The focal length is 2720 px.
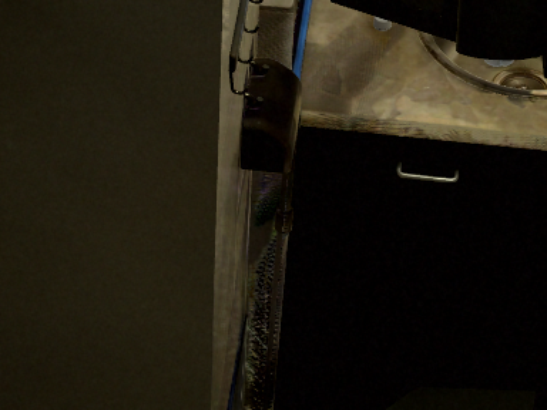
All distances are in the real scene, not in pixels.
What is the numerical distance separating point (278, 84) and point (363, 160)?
31.9 cm

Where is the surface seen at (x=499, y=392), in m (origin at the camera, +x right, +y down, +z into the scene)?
(0.401, 0.333, 4.840)

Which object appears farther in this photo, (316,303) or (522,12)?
(316,303)

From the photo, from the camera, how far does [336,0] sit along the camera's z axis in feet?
14.098

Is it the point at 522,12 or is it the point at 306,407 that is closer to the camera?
the point at 522,12

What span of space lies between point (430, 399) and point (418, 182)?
445 mm

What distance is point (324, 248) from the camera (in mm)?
4731

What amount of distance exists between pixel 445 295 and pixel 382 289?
0.362ft

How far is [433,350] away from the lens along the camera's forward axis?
4877mm

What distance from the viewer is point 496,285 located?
15.559 ft

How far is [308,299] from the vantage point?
15.829 feet

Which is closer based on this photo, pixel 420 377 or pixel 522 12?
pixel 522 12

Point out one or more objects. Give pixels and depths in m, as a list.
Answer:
- dark wall tissue box (267, 86): 4.298 m

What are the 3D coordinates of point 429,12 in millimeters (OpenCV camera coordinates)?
(233, -288, 4061)

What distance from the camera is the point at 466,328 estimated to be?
15.833ft

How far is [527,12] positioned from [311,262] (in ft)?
3.100

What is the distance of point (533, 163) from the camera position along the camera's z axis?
4532 millimetres

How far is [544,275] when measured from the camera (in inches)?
185.47
